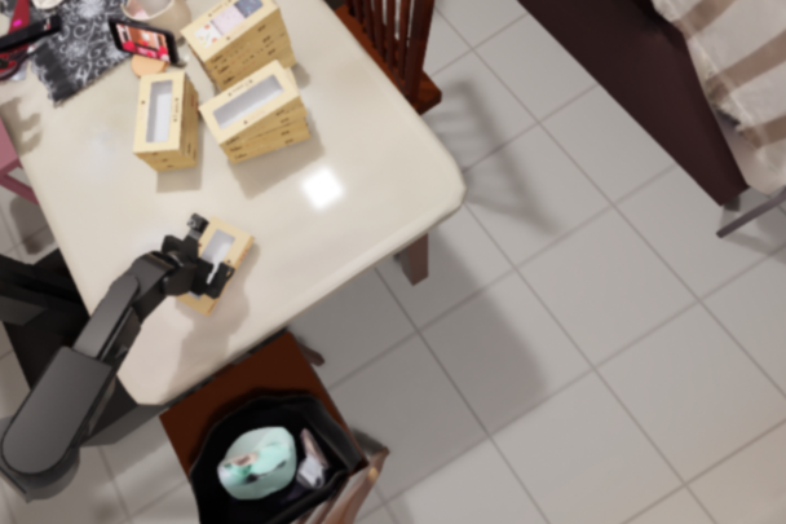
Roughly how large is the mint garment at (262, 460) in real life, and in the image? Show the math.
Actual size ≈ 16.4 cm
Edge pixels: (219, 480), (294, 446)
Apparent size = √((294 − 219)² + (480 − 446)²) = 82 px
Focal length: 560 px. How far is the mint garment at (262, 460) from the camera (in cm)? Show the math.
Depth = focal length × actual size / apparent size = 560 × 16.4 / 82 = 112.0 cm
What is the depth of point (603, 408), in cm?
161.0
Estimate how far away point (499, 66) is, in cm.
197.0
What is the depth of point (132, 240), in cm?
118.3
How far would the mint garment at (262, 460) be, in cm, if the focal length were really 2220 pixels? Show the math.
Depth = focal length × actual size / apparent size = 2220 × 16.4 / 82 = 444.0 cm
